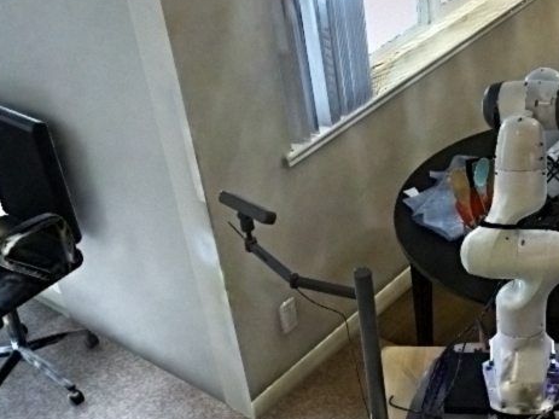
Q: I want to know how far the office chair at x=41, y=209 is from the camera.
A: Approximately 3.55 metres.
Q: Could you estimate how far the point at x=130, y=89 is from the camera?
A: Approximately 2.96 metres.
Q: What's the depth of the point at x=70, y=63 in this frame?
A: Approximately 3.12 metres.
